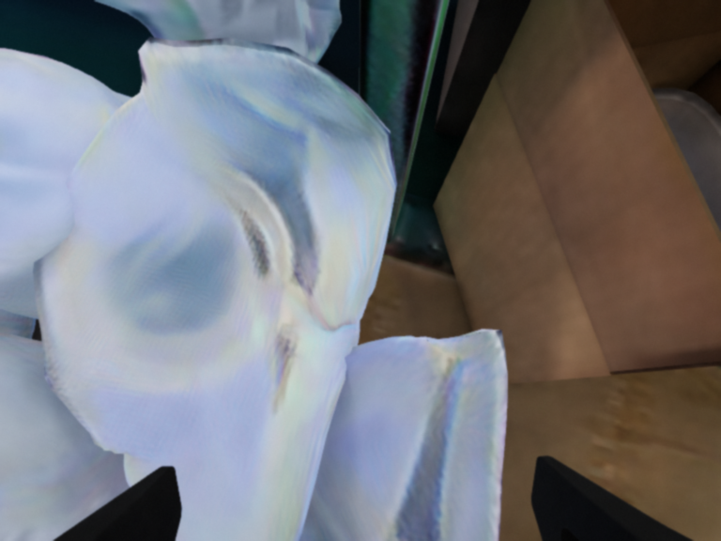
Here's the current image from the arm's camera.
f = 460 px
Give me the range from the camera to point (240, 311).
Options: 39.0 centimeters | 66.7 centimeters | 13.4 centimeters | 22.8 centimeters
22.8 centimeters
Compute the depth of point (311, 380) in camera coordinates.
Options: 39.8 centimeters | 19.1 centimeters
19.1 centimeters
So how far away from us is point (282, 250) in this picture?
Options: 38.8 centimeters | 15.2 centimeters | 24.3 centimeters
24.3 centimeters
